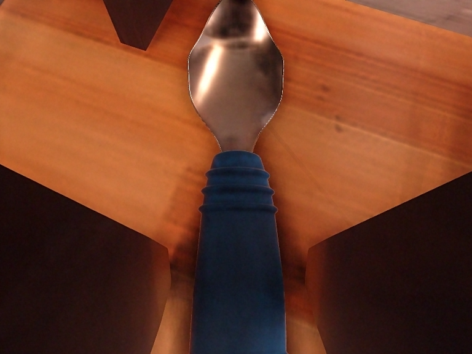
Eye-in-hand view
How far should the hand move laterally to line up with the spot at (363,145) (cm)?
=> 3.9 centimeters right
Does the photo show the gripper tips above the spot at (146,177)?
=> No
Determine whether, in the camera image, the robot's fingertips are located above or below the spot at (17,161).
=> Below
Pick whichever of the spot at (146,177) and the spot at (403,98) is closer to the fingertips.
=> The spot at (146,177)
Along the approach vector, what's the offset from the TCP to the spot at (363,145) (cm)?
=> 2.7 centimeters
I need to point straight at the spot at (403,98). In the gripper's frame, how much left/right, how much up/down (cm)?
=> 5.4 centimeters right, 3.7 centimeters up
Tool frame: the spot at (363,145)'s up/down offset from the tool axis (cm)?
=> 2.4 centimeters up
